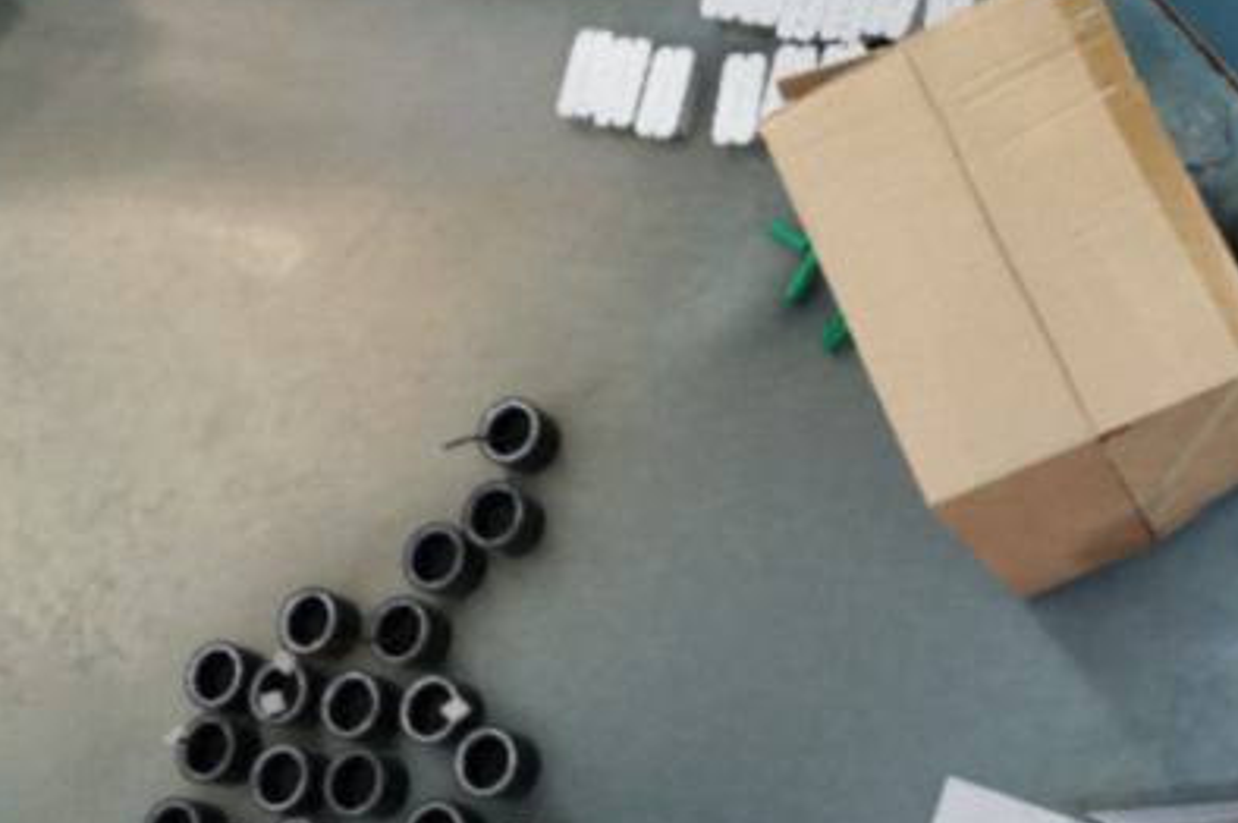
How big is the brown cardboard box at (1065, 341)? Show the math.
Real size: about 41.5 cm
Opposite edges: (925, 28), (1156, 545)
Apparent size = sqrt((1156 - 925)^2 + (545 - 28)^2) = 566 px
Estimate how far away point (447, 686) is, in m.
1.413
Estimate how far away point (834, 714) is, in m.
1.343
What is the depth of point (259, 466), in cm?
158.9
